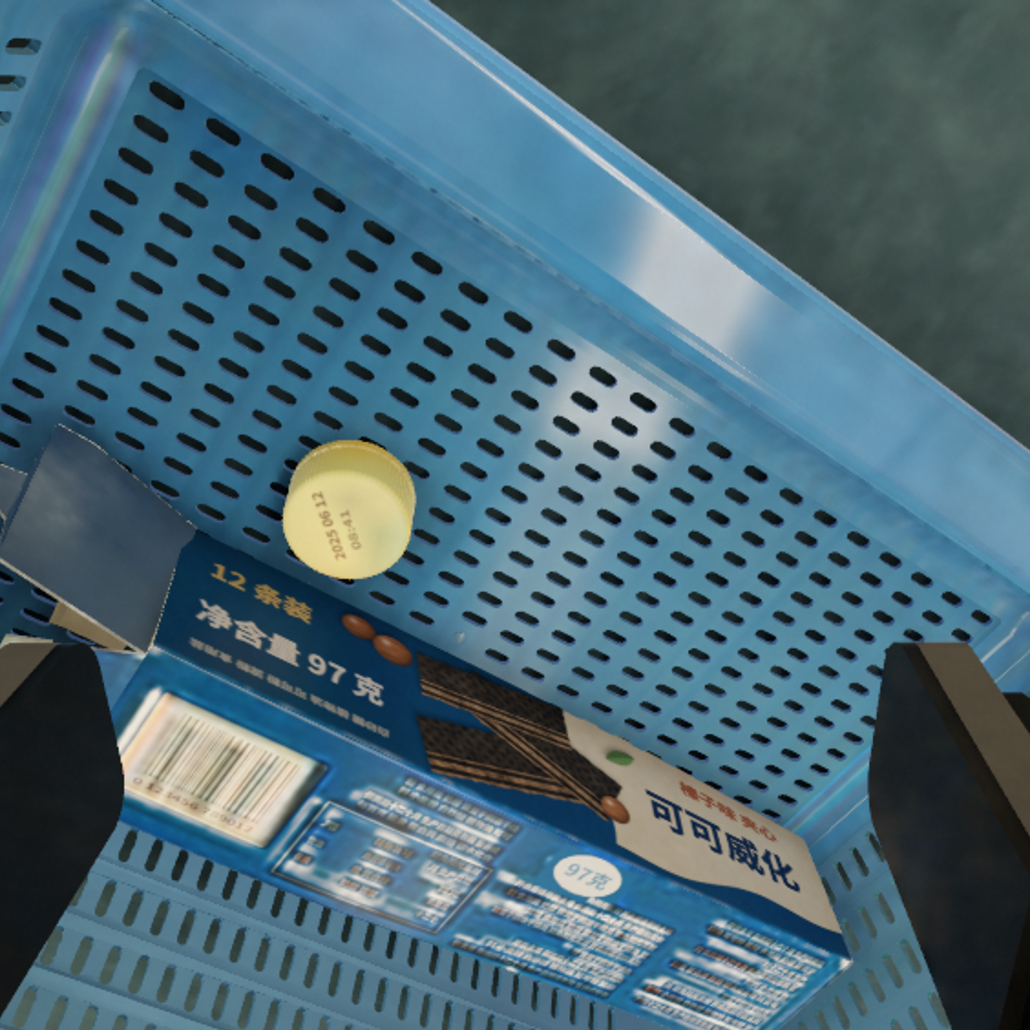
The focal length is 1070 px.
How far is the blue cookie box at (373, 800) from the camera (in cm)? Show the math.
Actual size: about 7.3 cm
Edges: (317, 903), (455, 655)
Apparent size = sqrt((455 - 317)^2 + (903 - 655)^2) = 284 px
Distance from the camera = focal length * actual size / apparent size = 1070 * 7.3 / 284 = 27.5 cm
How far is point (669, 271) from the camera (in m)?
0.138
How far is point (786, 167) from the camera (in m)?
0.235
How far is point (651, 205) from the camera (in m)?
0.133
